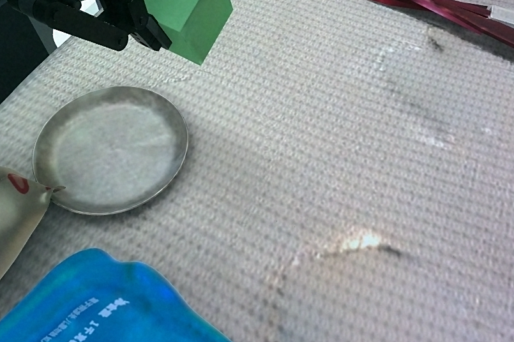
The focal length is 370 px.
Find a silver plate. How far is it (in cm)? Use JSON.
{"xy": [129, 130], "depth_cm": 36.1}
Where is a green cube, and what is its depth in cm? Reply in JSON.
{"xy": [201, 6], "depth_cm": 23.8}
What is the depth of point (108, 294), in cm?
21.8
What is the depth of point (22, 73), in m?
0.54
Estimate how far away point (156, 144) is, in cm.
35.3
